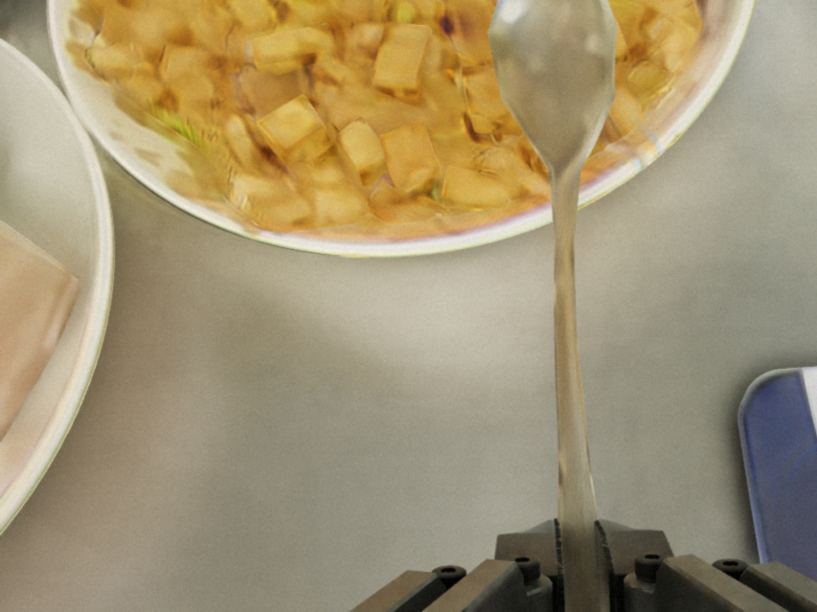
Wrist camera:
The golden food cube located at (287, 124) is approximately 19 mm in width.
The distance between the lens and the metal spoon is 290 mm.
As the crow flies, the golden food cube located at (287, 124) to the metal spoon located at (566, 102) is 96 mm.
